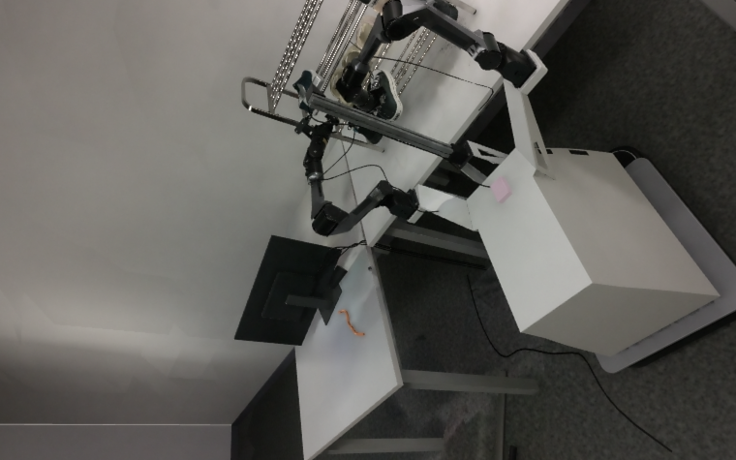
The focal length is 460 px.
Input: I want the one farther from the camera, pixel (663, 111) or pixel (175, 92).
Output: Pixel (175, 92)
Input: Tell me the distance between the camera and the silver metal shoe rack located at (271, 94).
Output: 1.83 meters
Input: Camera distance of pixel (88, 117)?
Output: 2.15 meters
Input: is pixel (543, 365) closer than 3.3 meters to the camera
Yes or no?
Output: Yes
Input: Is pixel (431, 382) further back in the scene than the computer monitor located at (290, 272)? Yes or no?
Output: No
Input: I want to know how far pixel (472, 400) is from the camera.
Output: 2.26 meters
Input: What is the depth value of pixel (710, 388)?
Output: 1.42 meters
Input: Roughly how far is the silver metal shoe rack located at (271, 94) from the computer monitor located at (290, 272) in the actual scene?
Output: 0.74 meters
